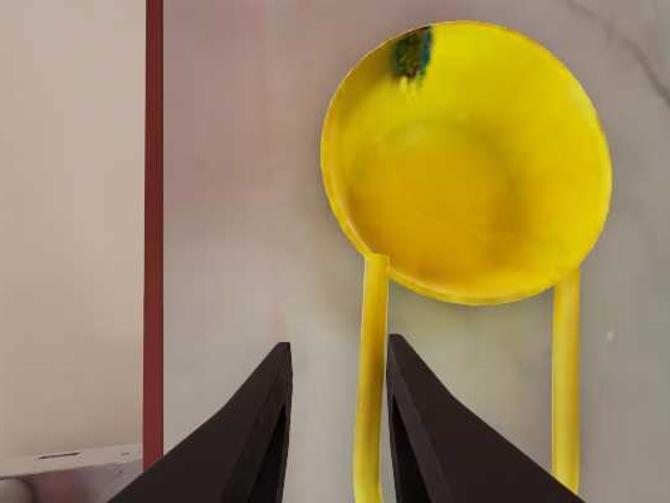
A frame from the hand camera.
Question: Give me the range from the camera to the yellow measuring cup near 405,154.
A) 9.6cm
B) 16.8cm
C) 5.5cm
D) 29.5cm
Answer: B)

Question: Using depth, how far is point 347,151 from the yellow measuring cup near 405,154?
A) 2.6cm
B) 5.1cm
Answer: A)

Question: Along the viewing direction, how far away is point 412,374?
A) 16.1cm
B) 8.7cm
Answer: B)

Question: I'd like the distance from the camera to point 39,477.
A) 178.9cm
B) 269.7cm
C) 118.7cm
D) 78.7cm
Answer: D)

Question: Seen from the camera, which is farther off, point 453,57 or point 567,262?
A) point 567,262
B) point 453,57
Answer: B)

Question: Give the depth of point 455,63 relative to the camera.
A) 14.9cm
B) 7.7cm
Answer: A)

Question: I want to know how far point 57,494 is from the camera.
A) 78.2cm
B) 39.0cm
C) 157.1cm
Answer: A)

